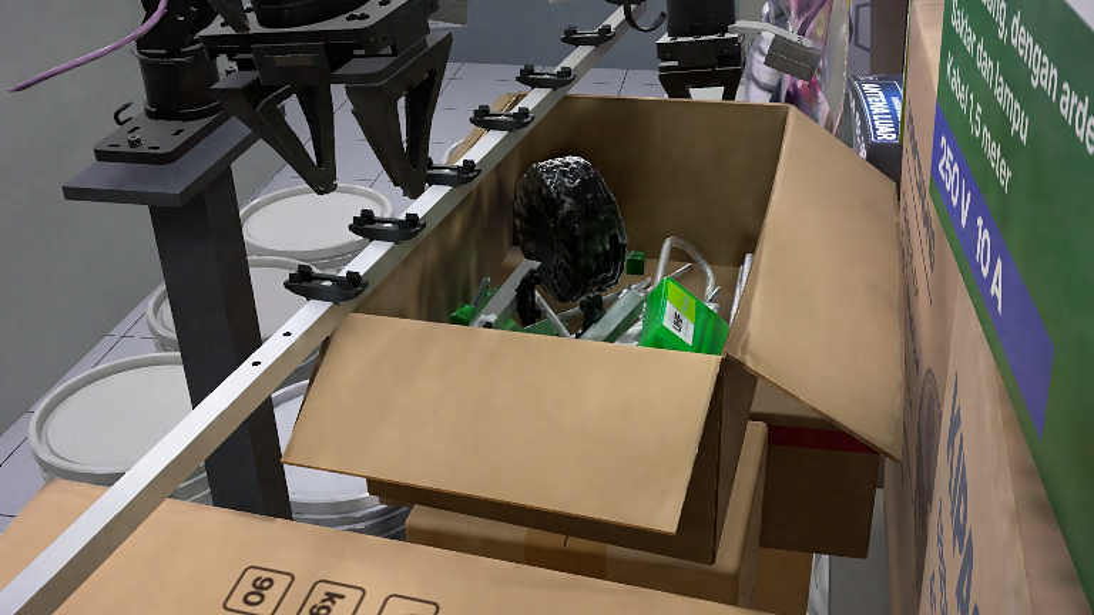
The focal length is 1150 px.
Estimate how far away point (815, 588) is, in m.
1.295
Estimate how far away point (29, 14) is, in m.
2.221
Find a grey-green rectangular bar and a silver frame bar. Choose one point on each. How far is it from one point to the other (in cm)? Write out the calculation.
Grey-green rectangular bar: at (611, 325), depth ≈ 78.7 cm
Silver frame bar: at (165, 467), depth ≈ 49.0 cm
Offset in the image plane ≈ 21.4 cm
Depth offset = 78.7 − 49.0 = 29.7 cm
Distance = √(offset in the image plane² + depth offset²) = √(21.4² + 29.7²) = 36.6 cm
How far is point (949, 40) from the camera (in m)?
0.340
